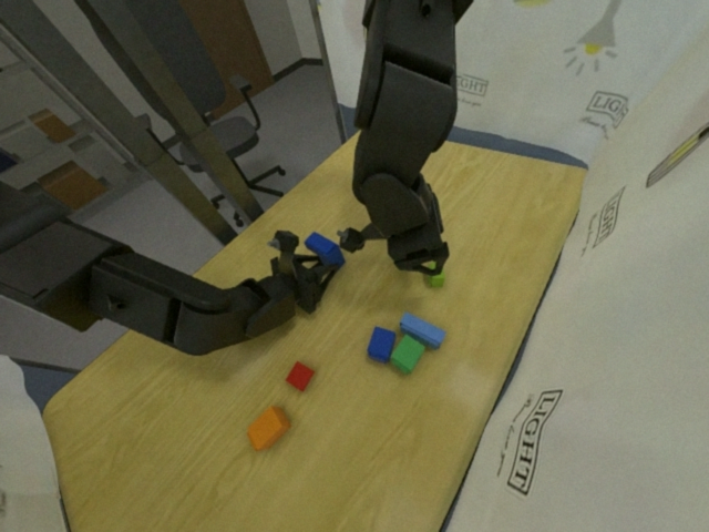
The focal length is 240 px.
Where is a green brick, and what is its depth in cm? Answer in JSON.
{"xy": [414, 351], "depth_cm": 33.7}
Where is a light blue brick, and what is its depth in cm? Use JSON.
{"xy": [424, 336], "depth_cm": 34.8}
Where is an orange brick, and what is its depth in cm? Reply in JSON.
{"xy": [278, 426], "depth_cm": 31.6}
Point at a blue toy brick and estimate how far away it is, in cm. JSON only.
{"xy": [330, 248], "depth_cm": 42.8}
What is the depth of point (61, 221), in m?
0.311
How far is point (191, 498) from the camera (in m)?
0.316
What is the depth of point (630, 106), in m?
0.389
